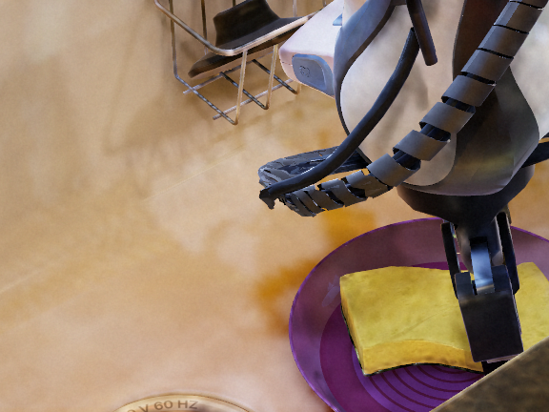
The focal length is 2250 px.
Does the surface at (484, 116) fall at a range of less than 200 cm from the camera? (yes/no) Yes
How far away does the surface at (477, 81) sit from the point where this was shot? Looks like 87.0 cm.
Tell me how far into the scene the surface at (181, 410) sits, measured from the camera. I'd say 124.1 cm.
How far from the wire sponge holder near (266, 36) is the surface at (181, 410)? Roughly 21.3 cm in a straight line.
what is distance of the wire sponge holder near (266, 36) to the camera 125.0 cm from the camera.
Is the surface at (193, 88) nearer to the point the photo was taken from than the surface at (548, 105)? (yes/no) No
